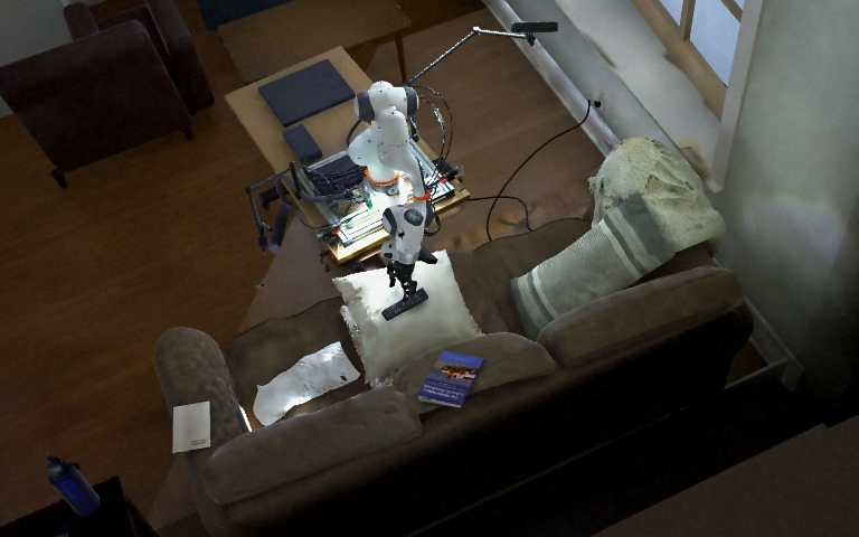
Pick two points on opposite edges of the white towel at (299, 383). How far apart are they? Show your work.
Actual size: about 40.4 cm
Edge pixels: (252, 408), (347, 358)
Apparent size = sqrt((347 - 252)^2 + (408 - 358)^2) = 107 px
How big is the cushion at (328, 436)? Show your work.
Actual size: about 68.6 cm
Edge pixels: (203, 480), (409, 408)
Apparent size = sqrt((409 - 203)^2 + (480 - 408)^2) = 218 px
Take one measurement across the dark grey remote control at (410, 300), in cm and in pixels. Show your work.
Actual size: about 17.9 cm
Edge pixels: (383, 317), (425, 292)
Apparent size = sqrt((425 - 383)^2 + (317 - 292)^2) = 49 px
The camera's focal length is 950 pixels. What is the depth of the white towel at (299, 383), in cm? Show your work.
Depth = focal length * actual size / apparent size = 950 * 40.4 / 107 = 358.7 cm
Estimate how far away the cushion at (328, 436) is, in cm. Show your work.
Depth = focal length * actual size / apparent size = 950 * 68.6 / 218 = 298.9 cm
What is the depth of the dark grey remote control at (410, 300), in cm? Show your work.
Depth = focal length * actual size / apparent size = 950 * 17.9 / 49 = 347.0 cm
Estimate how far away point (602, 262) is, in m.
3.579
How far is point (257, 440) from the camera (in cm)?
306.8
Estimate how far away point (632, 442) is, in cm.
380.3
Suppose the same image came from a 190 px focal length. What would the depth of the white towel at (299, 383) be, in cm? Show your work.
Depth = focal length * actual size / apparent size = 190 * 40.4 / 107 = 71.7 cm
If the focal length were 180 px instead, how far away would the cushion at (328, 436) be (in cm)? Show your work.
Depth = focal length * actual size / apparent size = 180 * 68.6 / 218 = 56.6 cm
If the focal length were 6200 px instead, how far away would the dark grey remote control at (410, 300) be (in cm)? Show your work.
Depth = focal length * actual size / apparent size = 6200 * 17.9 / 49 = 2264.9 cm
